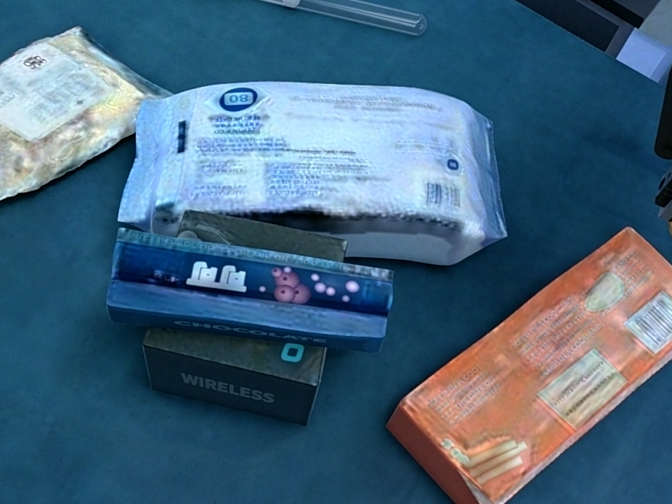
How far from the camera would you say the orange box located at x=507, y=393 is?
0.540 m.
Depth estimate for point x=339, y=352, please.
0.595 m.
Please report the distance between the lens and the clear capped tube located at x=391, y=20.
0.729 m.
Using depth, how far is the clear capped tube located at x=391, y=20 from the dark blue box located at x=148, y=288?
0.358 m.
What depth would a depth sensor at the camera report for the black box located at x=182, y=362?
0.508 m.
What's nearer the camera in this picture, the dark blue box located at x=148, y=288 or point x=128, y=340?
The dark blue box located at x=148, y=288.
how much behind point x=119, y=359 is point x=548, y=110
0.148 m.
